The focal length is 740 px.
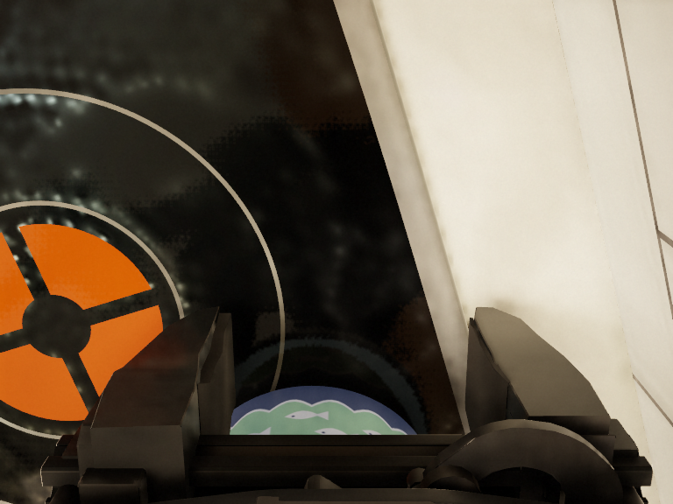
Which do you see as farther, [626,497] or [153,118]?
[153,118]

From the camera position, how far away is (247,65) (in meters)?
0.155

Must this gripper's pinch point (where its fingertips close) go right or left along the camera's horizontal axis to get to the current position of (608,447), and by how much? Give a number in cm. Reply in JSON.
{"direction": "right", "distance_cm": 4.1}

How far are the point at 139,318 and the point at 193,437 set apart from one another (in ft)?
0.186

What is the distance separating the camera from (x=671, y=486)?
0.586ft

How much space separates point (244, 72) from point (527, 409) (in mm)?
89

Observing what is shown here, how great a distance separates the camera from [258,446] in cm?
12.6

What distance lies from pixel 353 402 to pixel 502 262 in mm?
48

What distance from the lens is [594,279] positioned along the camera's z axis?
0.175 metres

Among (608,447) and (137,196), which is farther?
(137,196)

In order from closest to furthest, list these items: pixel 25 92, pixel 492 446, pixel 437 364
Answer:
pixel 492 446 → pixel 25 92 → pixel 437 364

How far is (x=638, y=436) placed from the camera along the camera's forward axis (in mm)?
188

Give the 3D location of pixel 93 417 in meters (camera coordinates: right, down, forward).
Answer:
(-0.039, 0.027, 0.119)

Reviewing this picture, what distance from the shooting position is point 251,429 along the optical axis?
0.165 metres

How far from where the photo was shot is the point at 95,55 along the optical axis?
6.07 inches

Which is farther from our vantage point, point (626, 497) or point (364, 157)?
point (364, 157)

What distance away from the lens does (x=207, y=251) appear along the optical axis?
6.61 inches

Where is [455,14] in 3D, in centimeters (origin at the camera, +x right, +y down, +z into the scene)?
(2.5, -5.0, 15.6)

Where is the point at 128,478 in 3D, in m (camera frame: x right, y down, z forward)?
(-0.032, 0.035, 0.114)

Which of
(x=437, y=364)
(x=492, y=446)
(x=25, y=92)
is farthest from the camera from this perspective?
(x=437, y=364)

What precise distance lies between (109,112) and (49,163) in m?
0.018

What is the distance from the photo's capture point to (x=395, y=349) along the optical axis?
0.577 feet

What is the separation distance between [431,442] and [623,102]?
6.9 cm

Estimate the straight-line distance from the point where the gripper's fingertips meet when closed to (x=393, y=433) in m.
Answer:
0.020

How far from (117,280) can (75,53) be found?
0.051 metres

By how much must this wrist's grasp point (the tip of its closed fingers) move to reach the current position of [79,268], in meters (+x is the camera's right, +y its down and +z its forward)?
(-0.061, -0.022, 0.002)
